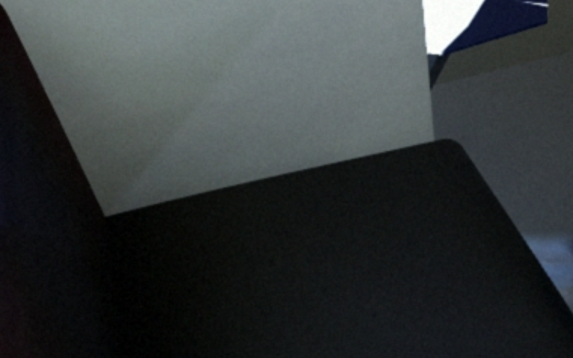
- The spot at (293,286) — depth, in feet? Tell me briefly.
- About 4.3 ft from the camera.
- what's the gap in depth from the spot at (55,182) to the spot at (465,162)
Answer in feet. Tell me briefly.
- Roughly 1.0 ft farther from the camera.
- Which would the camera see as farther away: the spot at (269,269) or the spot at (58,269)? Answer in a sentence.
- The spot at (269,269), it's more distant.
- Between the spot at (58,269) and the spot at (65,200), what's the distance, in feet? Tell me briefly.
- Close to 0.6 ft.
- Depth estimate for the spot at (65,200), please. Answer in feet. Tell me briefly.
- Looks like 4.0 ft.
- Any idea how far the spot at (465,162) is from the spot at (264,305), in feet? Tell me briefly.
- About 1.1 ft, straight-line.
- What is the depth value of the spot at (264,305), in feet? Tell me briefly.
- Around 4.3 ft.
